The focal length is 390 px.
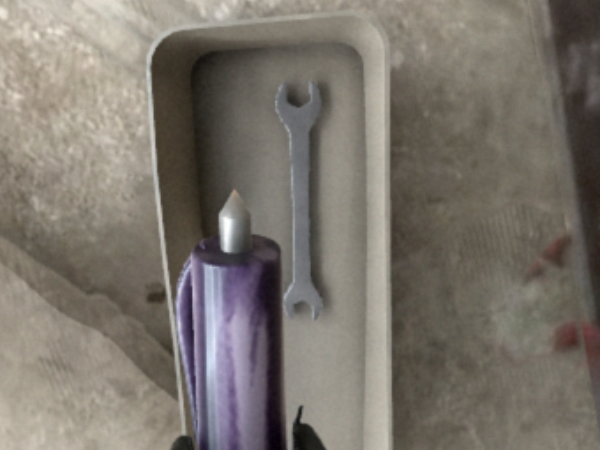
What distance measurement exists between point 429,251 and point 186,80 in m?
0.132

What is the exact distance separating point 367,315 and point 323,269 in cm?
2.6

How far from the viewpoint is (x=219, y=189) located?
166 millimetres

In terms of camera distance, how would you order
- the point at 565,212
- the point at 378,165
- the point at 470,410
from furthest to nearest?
the point at 470,410 > the point at 565,212 > the point at 378,165

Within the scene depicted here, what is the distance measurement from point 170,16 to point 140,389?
0.567 ft

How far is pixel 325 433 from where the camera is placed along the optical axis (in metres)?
0.202

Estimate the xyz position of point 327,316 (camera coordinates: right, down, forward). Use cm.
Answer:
(0.9, 3.7, 18.4)

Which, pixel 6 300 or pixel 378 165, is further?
pixel 6 300

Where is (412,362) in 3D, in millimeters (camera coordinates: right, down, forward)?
(49, 61, 211)

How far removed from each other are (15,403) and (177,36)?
0.630 ft

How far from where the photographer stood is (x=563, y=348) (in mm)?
220

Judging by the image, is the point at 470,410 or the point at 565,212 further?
the point at 470,410

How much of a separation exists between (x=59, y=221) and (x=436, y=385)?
0.633 feet

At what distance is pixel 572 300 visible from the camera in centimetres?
21.3

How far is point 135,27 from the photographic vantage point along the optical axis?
143mm

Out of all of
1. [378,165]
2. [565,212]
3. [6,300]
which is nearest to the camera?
[378,165]

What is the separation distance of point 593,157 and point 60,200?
0.759 feet

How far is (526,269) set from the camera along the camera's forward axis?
0.204 meters

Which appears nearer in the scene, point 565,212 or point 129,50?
point 129,50

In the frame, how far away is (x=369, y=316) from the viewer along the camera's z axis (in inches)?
6.99

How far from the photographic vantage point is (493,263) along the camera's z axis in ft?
0.660

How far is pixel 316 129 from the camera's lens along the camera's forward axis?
159 millimetres

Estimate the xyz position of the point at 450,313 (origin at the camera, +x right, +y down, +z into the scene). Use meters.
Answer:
(0.066, 0.037, 0.206)
